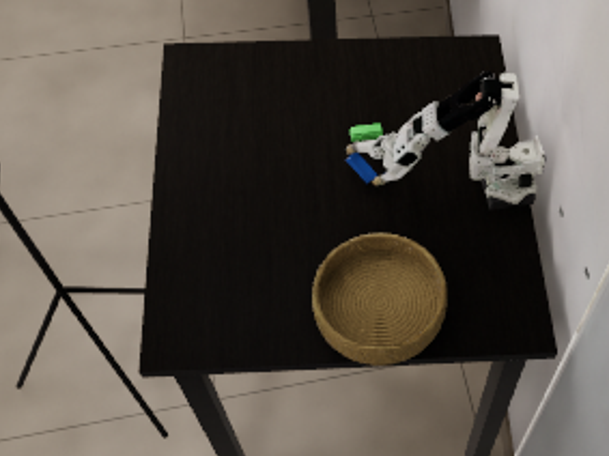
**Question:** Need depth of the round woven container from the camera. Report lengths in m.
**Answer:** 1.34 metres

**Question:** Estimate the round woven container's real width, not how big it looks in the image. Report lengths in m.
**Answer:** 0.21 metres

